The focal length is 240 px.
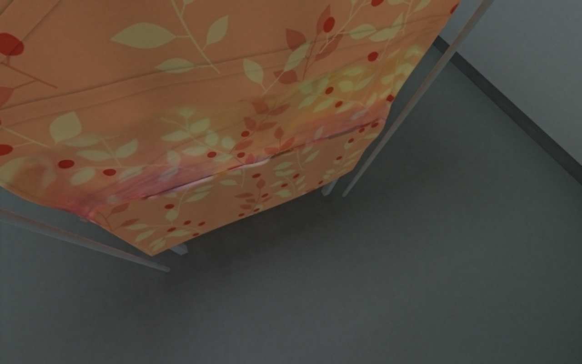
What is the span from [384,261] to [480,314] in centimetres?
57.5

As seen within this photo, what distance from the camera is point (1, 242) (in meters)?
1.253

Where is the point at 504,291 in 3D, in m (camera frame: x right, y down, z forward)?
(1.249, 0.640, 1.397)

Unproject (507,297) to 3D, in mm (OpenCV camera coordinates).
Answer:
(1251, 670, 1382)

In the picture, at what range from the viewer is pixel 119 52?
1.170 feet

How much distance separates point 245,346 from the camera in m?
1.157

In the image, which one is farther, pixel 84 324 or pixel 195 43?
pixel 84 324

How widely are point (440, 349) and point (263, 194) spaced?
1.225 m

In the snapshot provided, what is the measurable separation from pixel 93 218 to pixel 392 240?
144.2 cm

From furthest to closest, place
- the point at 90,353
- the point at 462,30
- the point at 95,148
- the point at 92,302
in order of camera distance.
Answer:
1. the point at 92,302
2. the point at 90,353
3. the point at 462,30
4. the point at 95,148

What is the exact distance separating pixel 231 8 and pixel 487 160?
7.100 ft

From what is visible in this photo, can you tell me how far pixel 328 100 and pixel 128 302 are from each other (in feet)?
4.391

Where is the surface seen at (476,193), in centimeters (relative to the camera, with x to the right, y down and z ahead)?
(130.7, 7.9, 168.4)

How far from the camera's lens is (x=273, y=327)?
120.3 centimetres

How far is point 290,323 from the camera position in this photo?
1219 mm

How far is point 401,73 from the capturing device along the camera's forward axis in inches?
29.32

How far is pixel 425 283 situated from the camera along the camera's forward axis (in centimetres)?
137.4

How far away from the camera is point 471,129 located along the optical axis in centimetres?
195.8

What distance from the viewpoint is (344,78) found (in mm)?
631

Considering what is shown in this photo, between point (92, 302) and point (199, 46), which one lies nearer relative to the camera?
point (199, 46)

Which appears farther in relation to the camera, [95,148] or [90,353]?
[90,353]

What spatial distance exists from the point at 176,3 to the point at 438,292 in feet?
5.497

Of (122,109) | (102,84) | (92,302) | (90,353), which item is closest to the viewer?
(102,84)
